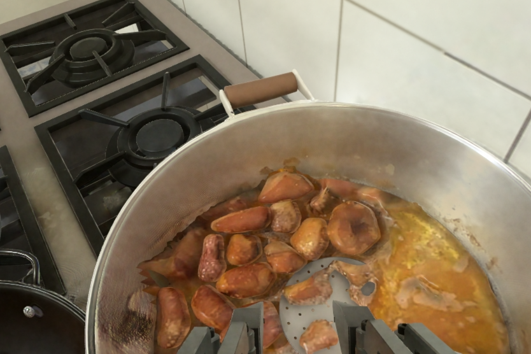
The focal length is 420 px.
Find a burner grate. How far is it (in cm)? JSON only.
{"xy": [2, 39], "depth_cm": 87.3}
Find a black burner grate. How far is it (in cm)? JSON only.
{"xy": [42, 128], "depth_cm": 66.9}
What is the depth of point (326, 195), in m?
0.468
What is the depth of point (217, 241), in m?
0.442
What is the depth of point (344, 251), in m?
0.423
